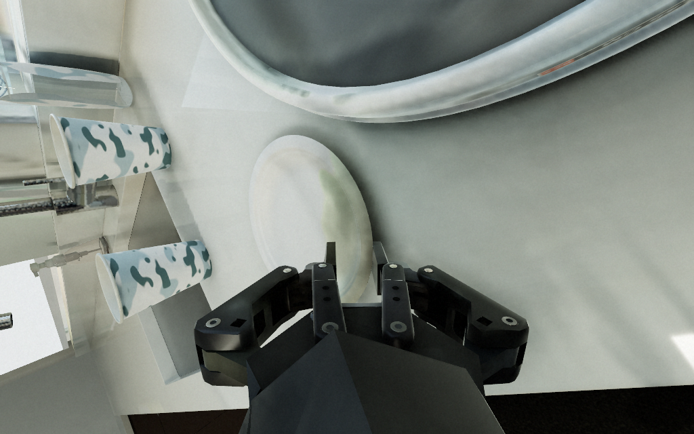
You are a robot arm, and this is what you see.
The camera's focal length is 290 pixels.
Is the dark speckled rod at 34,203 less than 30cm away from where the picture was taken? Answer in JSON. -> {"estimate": false}
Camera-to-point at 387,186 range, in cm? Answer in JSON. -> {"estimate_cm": 19.5}
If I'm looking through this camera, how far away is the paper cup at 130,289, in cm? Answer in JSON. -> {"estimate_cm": 33.6}
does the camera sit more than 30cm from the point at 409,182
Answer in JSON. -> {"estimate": false}
